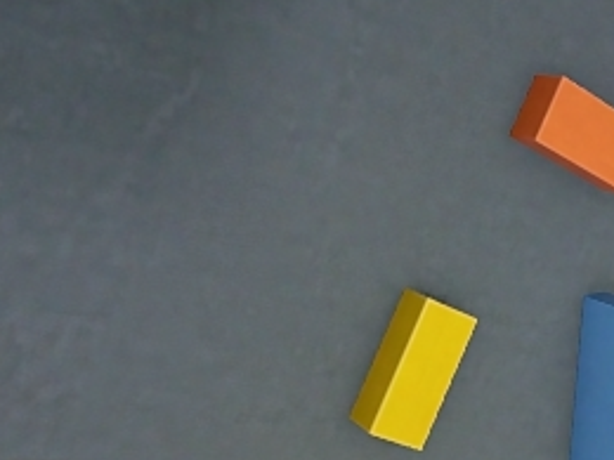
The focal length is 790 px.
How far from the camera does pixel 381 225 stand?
32.5 centimetres

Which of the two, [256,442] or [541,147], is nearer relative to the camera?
[256,442]

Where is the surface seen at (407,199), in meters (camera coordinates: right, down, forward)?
(0.038, -0.013, 0.329)

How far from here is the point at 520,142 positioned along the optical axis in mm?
353

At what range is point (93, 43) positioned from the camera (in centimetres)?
24.3

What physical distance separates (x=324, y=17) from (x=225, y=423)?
0.512 ft

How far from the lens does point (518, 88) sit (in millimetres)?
347

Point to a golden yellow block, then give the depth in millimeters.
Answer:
[409,359], 329 millimeters

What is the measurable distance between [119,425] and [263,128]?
4.66 inches

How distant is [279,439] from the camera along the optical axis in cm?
32.2

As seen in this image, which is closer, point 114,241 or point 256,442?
point 114,241

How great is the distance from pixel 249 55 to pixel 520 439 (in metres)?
0.224

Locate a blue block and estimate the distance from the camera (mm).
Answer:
[612, 406], 391 mm

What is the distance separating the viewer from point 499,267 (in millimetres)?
364

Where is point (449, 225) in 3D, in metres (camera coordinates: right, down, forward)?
(0.055, -0.003, 0.344)

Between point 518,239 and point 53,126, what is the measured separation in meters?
0.212

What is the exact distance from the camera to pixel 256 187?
290 millimetres

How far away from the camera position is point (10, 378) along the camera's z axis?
25.5 cm
